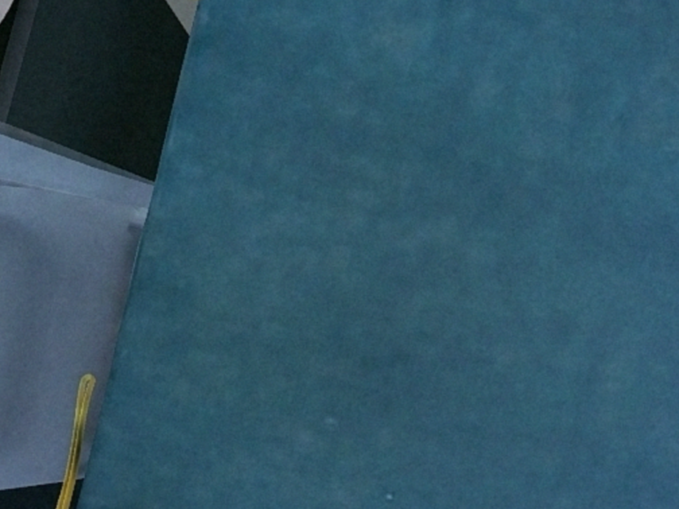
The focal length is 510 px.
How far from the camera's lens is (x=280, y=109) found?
0.911ft

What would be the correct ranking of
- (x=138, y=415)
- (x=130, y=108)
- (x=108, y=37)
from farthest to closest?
(x=130, y=108)
(x=108, y=37)
(x=138, y=415)

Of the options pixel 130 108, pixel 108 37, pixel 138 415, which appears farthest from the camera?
pixel 130 108

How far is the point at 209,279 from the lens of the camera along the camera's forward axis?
27.7 centimetres

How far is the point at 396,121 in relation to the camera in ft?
0.91

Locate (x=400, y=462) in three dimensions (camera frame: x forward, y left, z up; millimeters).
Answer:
(278, -34, -116)

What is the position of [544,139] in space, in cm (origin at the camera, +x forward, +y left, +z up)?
(27.9, -11.1, 6.2)

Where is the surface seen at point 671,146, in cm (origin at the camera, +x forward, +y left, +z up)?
(28.0, -18.0, 5.9)

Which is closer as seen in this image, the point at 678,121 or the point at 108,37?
the point at 678,121

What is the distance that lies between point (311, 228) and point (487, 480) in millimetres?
171

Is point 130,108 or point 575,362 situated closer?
point 575,362

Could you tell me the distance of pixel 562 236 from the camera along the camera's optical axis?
0.916 feet

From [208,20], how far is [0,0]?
0.320 ft

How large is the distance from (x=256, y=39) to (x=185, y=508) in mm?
259

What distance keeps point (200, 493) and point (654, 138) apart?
316 millimetres

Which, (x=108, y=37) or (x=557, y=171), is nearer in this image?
(x=557, y=171)

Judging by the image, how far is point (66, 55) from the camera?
314mm

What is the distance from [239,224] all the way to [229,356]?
7.2 cm

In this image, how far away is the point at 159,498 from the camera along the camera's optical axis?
277mm

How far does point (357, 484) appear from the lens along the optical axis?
27.8 centimetres

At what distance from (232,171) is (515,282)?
0.542ft

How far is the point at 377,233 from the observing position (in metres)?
0.28

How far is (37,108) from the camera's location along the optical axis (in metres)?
0.30
